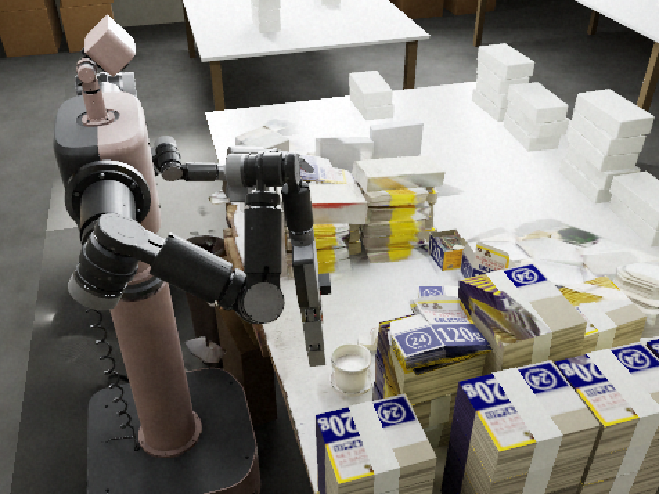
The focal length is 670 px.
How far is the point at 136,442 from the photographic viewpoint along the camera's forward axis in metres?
2.01

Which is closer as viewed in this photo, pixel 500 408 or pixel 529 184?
pixel 500 408

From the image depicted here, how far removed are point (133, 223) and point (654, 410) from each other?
0.93 metres

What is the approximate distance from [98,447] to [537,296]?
139.1 centimetres

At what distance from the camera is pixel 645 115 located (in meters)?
2.05

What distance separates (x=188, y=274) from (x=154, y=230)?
40.0cm

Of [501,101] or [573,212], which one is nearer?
[573,212]

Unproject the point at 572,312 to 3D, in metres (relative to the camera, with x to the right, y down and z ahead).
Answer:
(0.461, 0.124, 1.275)

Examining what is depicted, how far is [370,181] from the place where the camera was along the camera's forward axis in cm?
181.9

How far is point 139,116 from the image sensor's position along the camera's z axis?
1.43m

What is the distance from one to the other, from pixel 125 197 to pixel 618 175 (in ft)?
5.09

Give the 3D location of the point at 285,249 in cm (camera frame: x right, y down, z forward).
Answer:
(-12.0, 0.8, 183.0)

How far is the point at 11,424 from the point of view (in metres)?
2.38

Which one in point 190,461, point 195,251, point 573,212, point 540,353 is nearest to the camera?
point 195,251

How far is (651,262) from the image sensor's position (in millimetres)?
1810

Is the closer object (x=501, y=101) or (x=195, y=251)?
(x=195, y=251)

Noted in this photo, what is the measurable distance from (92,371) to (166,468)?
818 mm

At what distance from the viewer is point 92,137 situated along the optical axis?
4.419ft

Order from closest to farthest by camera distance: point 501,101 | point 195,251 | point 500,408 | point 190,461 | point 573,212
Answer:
1. point 500,408
2. point 195,251
3. point 190,461
4. point 573,212
5. point 501,101

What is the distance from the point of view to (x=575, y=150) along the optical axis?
2255 millimetres

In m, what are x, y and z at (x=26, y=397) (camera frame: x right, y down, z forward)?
(-1.138, 0.568, 2.483)

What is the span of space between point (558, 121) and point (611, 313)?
1216 mm

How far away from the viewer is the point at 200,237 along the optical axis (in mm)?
2396
